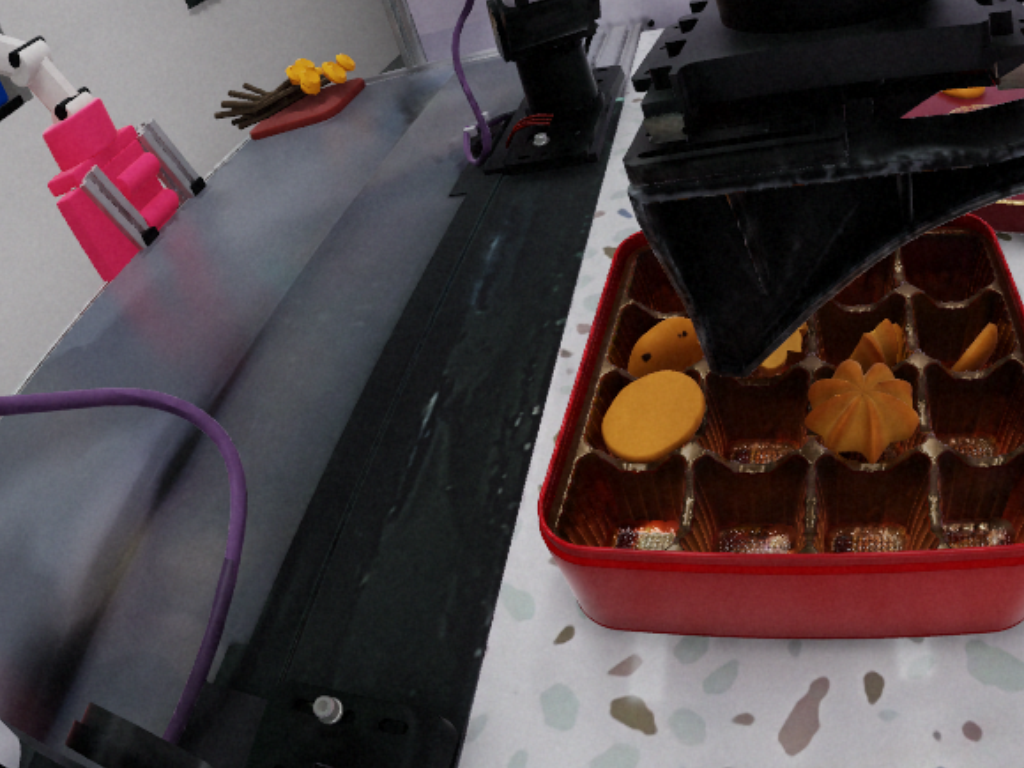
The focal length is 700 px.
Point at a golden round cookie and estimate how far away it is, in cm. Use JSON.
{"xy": [672, 400], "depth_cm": 26.6}
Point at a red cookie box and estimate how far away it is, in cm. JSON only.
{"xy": [628, 604], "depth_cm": 22.8}
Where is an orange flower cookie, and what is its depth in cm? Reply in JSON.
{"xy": [869, 400], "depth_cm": 23.3}
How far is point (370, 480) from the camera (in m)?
0.331
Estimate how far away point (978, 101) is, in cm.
49.0
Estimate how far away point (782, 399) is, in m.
0.273
